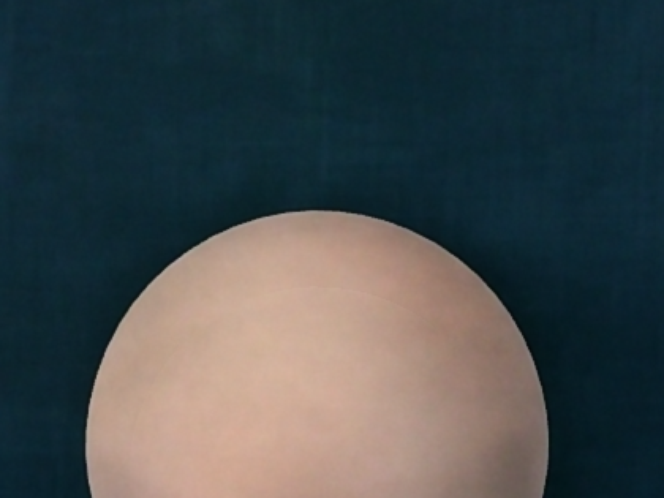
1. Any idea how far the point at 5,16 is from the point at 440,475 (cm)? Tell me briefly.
About 10 centimeters, straight-line.
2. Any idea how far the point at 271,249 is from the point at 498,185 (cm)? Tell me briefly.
About 6 centimeters, straight-line.
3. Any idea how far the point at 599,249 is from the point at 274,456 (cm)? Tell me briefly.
About 8 centimeters, straight-line.
